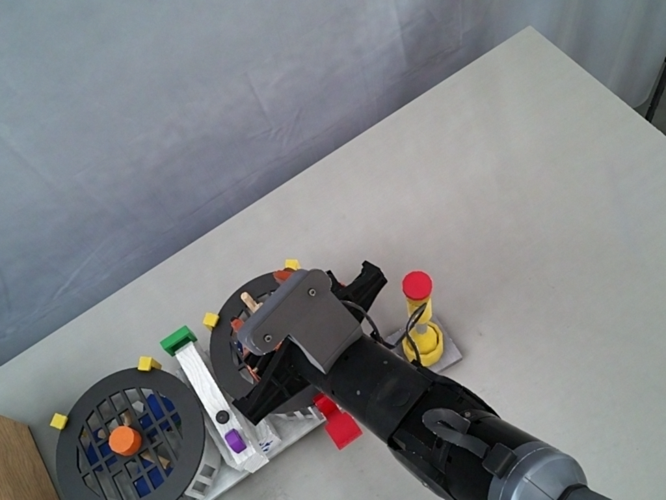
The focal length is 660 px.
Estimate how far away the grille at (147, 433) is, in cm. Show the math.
True size ≈ 14.8 cm
Edge pixels: (59, 433), (205, 433)
Size in pixels = 205 − 59 = 146 px
Distance = focal length × true size / size in pixels = 660 × 14.8 / 146 = 66.9 cm
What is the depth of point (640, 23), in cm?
131.2
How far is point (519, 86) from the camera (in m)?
0.887
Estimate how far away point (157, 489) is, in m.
0.612
